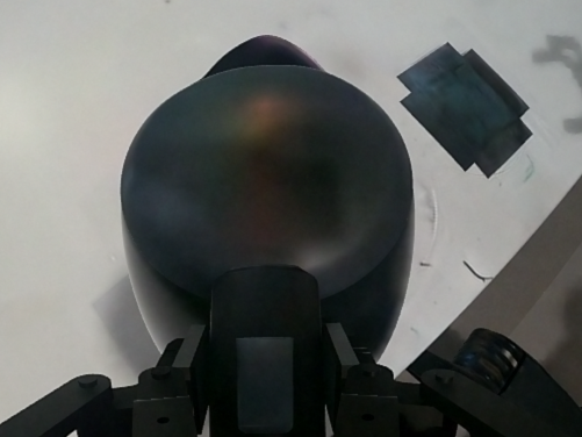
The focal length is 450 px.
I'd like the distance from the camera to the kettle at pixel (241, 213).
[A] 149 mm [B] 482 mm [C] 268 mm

A

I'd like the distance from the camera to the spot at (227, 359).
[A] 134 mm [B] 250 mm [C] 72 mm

A

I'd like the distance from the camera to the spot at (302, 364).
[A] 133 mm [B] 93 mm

A

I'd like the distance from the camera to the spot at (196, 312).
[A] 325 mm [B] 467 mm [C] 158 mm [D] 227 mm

C

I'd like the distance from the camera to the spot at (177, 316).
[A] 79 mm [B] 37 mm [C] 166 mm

C

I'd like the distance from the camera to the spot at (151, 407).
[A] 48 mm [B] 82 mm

B

